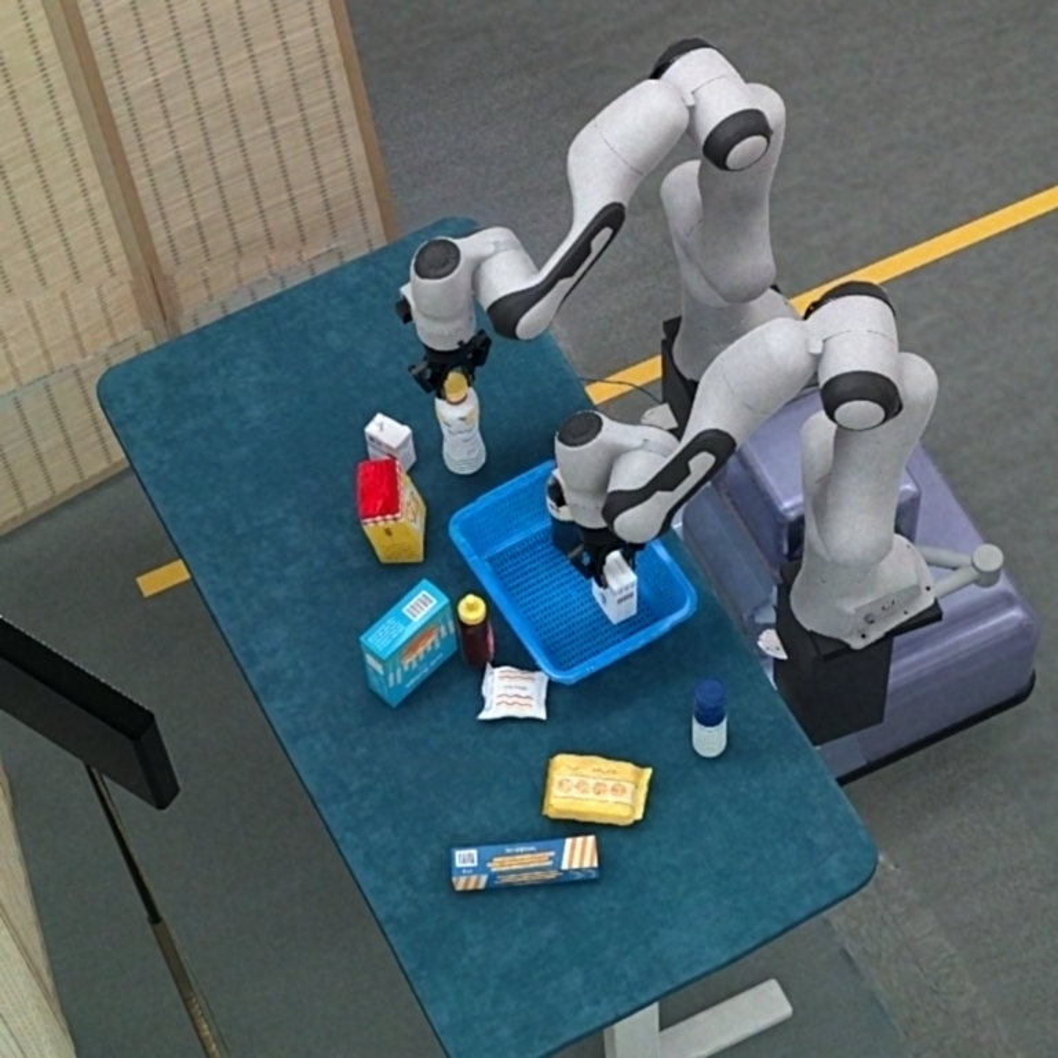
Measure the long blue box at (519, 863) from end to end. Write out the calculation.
Real span ≈ 21.4 cm
Edge pixels: (452, 869), (596, 857)
Span in pixels = √((596 − 452)² + (869 − 857)²) = 144 px
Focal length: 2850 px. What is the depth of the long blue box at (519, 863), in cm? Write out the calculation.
Depth = focal length × real span / span in pixels = 2850 × 21.4 / 144 = 423.5 cm
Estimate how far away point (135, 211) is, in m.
4.885
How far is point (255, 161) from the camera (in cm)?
494.1
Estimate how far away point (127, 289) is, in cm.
504.6
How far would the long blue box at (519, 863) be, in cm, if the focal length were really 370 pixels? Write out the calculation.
Depth = focal length × real span / span in pixels = 370 × 21.4 / 144 = 55.0 cm
